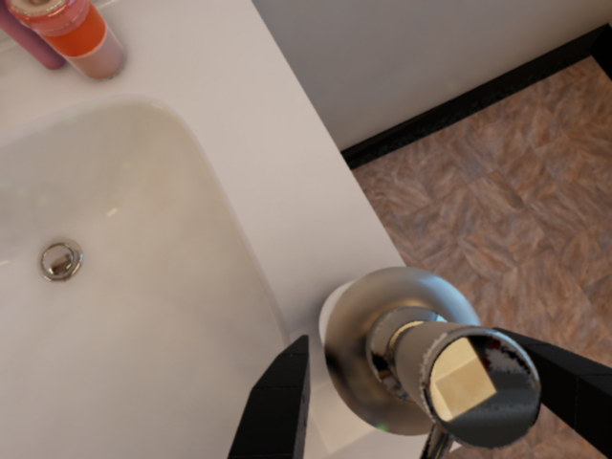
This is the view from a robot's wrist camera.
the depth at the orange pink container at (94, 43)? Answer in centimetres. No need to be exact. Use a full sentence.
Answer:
The orange pink container at (94, 43) sits 26 cm from the camera.
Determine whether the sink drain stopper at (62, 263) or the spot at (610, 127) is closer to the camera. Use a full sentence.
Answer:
Comparing how far the sink drain stopper at (62, 263) and the spot at (610, 127) are from the camera, the nearer is the sink drain stopper at (62, 263).
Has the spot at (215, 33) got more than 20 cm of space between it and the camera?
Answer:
yep
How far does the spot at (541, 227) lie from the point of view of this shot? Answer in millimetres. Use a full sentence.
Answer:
Looking through the camera, the spot at (541, 227) is about 1113 mm away.
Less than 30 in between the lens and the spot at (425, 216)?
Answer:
nope
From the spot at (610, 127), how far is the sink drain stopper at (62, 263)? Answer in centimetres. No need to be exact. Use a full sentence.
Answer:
The distance separating the spot at (610, 127) and the sink drain stopper at (62, 263) is roughly 159 cm.
